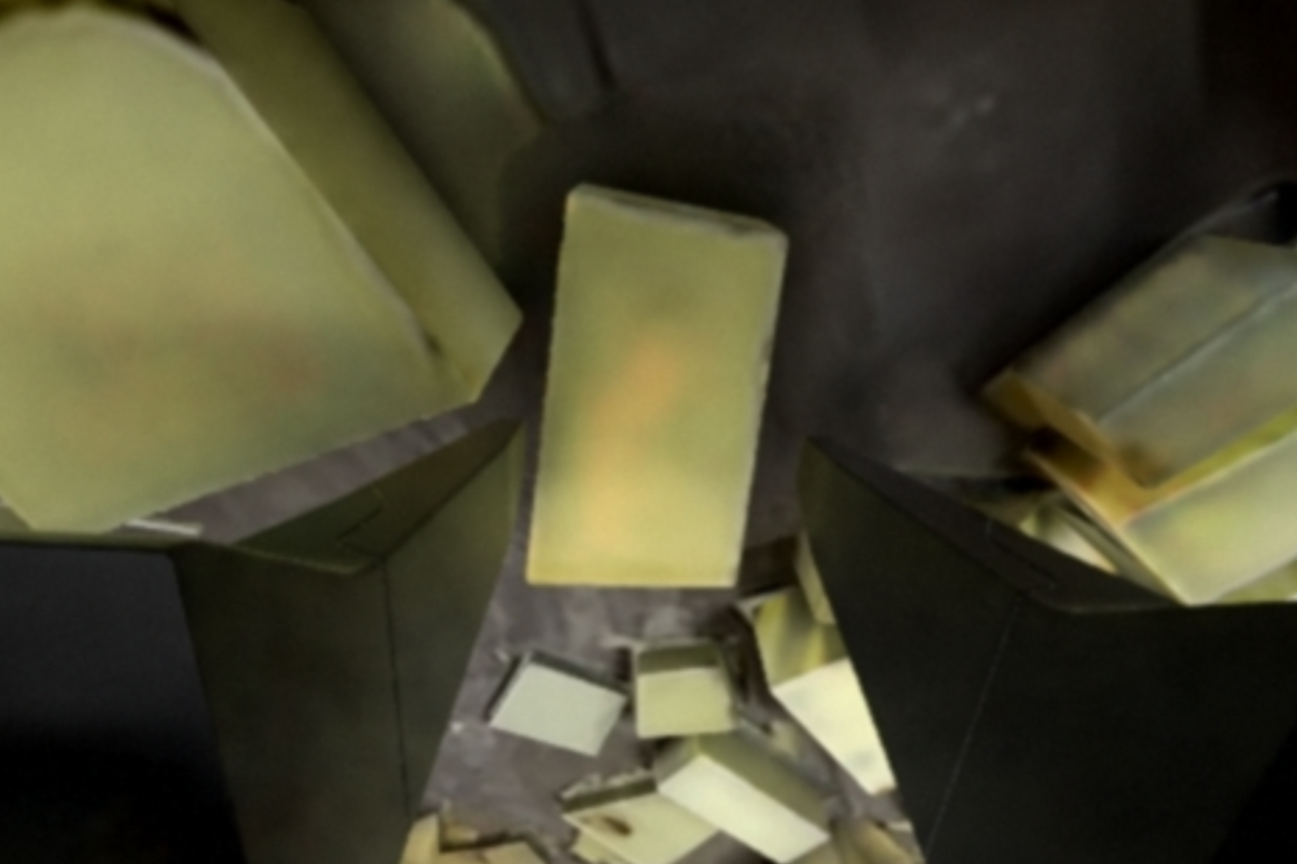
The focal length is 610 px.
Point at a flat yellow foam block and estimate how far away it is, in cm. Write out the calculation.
Location: (680, 339)
Endpoints: (545, 382), (762, 405)
Span in the image = sqrt((762 - 545)^2 + (405 - 382)^2) = 218 px
Actual span ≈ 3.5 cm
Depth = focal length * actual span / span in the image = 610 * 3.5 / 218 = 9.8 cm
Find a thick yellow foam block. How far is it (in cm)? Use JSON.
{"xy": [116, 306], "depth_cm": 7.1}
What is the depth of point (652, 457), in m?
0.102
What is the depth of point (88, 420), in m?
0.076
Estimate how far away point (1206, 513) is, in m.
0.094
